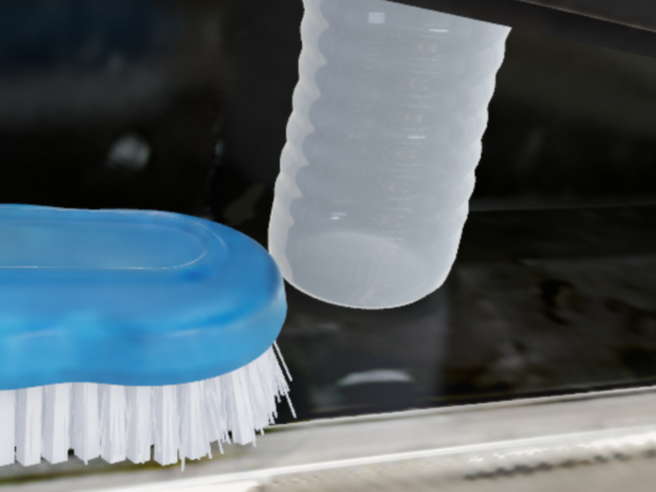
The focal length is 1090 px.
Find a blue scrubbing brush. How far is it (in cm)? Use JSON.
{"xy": [62, 301], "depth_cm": 24.2}
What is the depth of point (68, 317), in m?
0.239
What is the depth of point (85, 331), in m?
0.239
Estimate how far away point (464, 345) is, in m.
0.328
